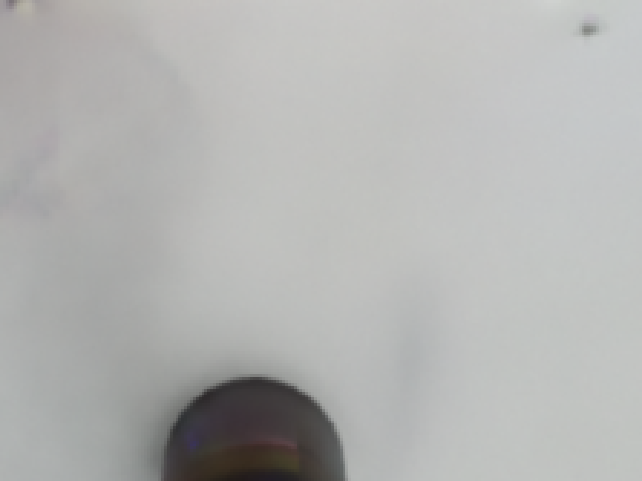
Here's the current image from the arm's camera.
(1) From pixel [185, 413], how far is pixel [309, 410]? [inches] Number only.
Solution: 1.7
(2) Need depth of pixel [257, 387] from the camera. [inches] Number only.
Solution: 16.5
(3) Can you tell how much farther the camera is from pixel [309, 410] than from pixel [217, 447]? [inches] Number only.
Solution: 2.7
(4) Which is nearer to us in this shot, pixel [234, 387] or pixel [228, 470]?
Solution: pixel [228, 470]
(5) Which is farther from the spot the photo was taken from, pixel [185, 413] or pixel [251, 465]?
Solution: pixel [185, 413]
